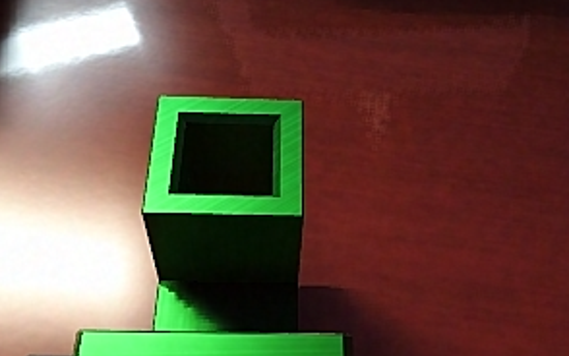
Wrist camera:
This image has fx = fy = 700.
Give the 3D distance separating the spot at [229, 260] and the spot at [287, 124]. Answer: My estimate is 2.4 centimeters.
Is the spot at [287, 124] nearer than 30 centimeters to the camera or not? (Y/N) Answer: Y
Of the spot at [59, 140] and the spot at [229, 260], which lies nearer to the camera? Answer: It's the spot at [229, 260].
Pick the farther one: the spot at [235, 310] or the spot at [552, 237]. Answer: Looks like the spot at [552, 237].
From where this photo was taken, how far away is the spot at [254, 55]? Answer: Estimated at 18.9 centimeters.
